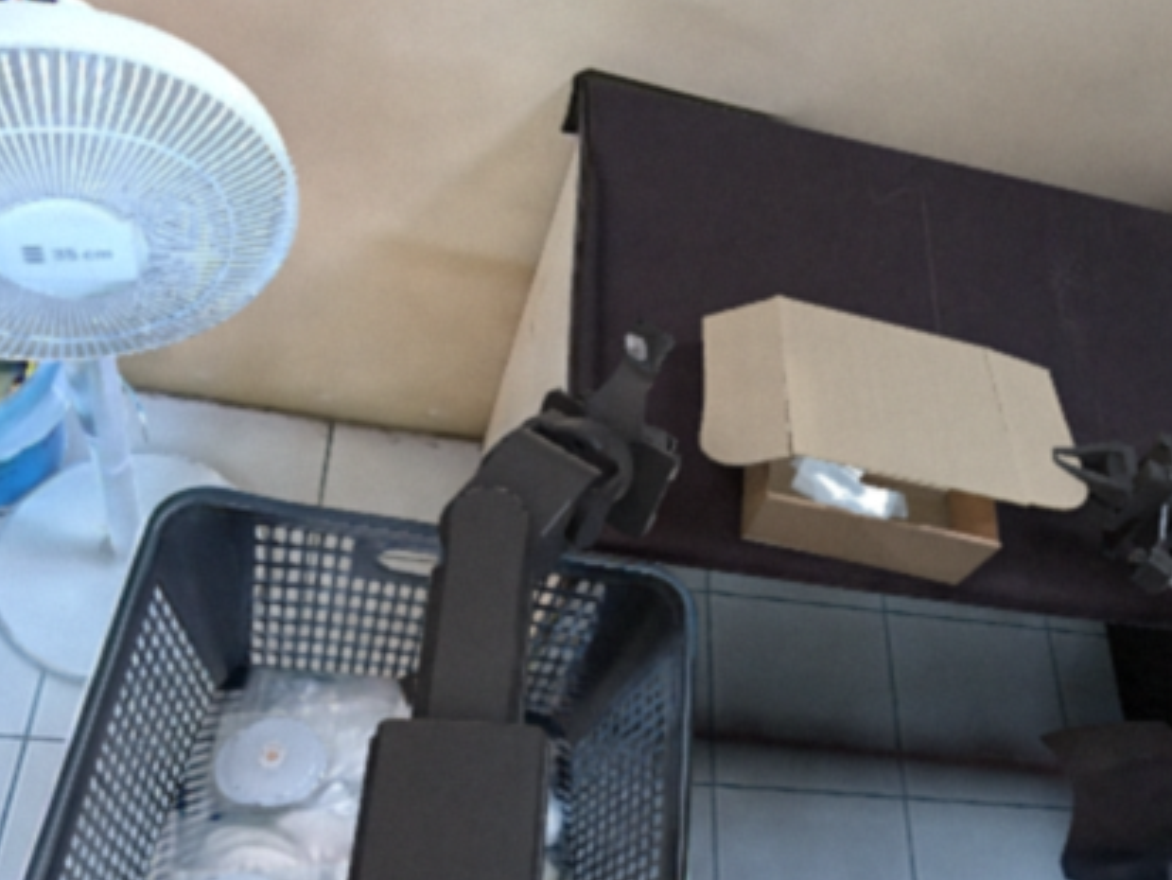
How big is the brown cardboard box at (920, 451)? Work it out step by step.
True span ≈ 32.9 cm
Edge pixels: (704, 404), (1086, 487)
Span in pixels = √((1086 - 704)² + (487 - 404)²) = 391 px
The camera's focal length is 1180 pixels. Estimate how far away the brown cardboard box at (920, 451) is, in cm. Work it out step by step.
Distance = focal length × true span / span in pixels = 1180 × 32.9 / 391 = 99.3 cm
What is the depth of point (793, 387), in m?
0.971
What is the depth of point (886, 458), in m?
0.942
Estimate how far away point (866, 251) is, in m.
1.234
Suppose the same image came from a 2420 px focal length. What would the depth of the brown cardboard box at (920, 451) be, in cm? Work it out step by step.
Distance = focal length × true span / span in pixels = 2420 × 32.9 / 391 = 203.6 cm
